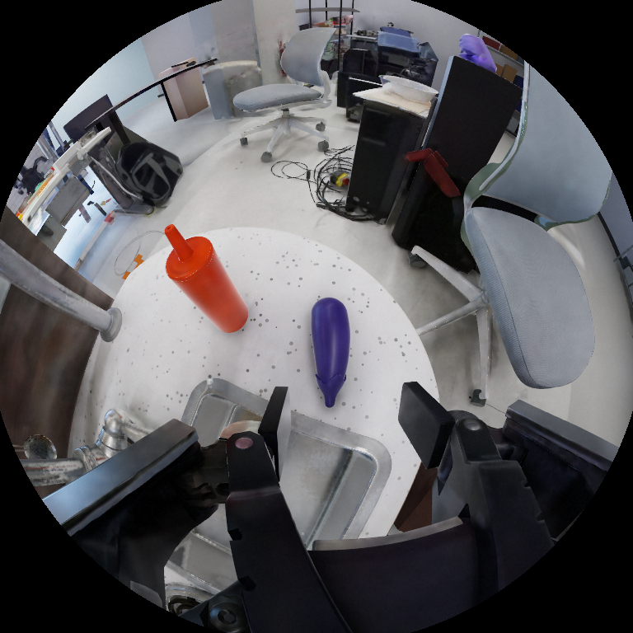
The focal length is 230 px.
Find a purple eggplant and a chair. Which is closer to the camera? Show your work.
Purple eggplant: at (333, 331), depth ≈ 16.6 cm
Chair: at (523, 313), depth ≈ 31.1 cm
Depths: 16.6 < 31.1
Answer: purple eggplant
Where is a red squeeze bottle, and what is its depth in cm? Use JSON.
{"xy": [225, 300], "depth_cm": 15.5}
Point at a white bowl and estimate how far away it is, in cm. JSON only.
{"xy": [412, 91], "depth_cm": 42.7}
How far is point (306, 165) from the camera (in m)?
1.134
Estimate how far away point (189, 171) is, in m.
1.184
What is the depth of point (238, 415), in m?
0.232
